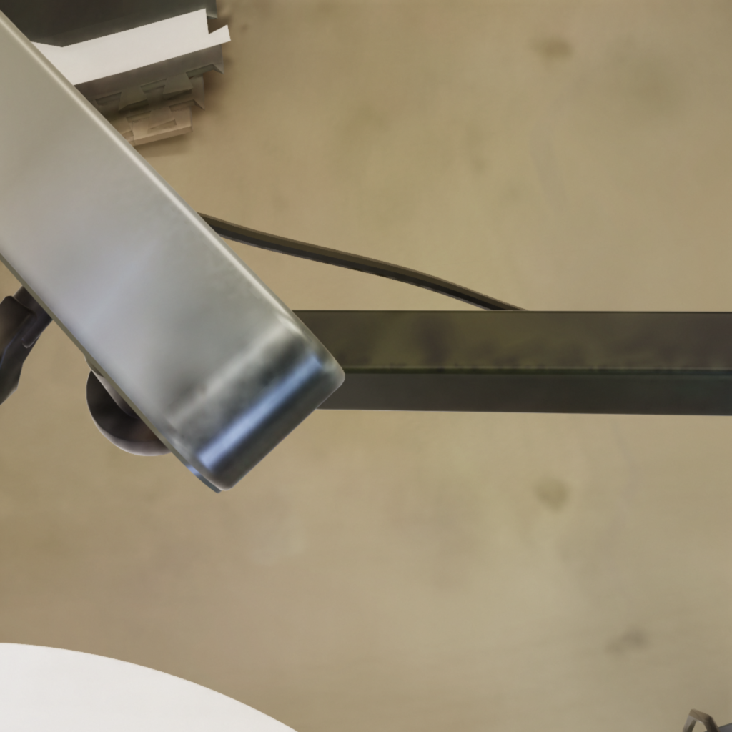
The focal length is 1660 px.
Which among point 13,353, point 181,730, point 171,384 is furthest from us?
point 181,730

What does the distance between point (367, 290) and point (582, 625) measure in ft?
1.60

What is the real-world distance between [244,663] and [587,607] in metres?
0.38

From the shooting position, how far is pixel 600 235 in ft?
6.64

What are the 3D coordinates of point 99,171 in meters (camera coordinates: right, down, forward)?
(-0.051, -0.037, 0.319)

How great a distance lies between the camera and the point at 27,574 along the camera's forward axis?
6.194 feet

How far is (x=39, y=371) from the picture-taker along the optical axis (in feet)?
6.57

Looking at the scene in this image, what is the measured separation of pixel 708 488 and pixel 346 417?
1.383 feet

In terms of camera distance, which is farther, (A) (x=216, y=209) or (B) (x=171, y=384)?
(A) (x=216, y=209)

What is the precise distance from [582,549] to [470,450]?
174 mm

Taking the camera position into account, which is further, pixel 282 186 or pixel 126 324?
pixel 282 186

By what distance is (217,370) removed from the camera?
30.2 cm

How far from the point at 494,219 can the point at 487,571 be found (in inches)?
17.95

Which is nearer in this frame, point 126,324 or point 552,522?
point 126,324

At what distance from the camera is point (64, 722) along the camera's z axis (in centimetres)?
106.3

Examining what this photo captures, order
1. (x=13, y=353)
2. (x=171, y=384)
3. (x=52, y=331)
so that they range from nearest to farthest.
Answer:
(x=171, y=384), (x=13, y=353), (x=52, y=331)

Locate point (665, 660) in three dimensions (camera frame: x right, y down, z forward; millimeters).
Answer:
(321, 316, 1784)

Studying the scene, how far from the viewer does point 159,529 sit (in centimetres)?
189.9

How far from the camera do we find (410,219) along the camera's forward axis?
205.6cm

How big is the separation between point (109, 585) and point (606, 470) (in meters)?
0.58

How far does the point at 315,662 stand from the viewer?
1815 millimetres

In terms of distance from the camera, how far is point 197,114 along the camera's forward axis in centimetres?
215.3

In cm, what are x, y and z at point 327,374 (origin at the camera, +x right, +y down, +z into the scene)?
(-0.7, 0.2, 30.9)
